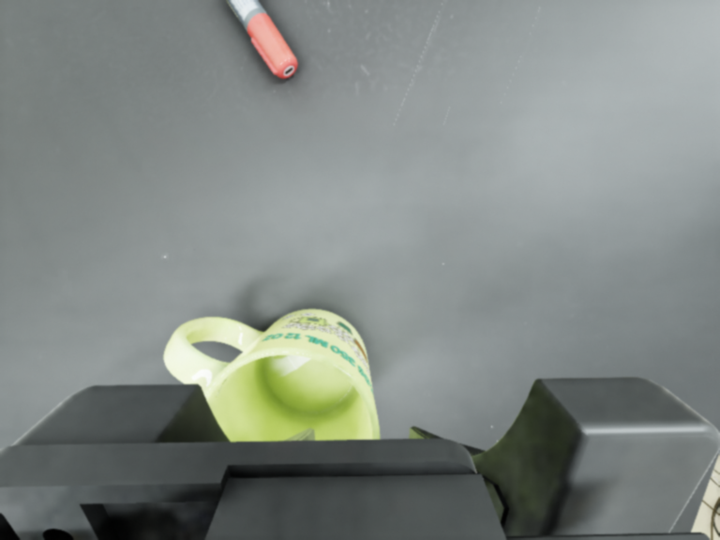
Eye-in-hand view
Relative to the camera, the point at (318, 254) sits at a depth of 22.8 cm.
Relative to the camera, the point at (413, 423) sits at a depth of 23.9 cm.
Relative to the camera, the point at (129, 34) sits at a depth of 21.4 cm.
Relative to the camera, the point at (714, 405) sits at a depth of 24.5 cm.
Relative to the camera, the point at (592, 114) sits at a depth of 22.6 cm.
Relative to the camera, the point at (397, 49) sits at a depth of 21.9 cm.
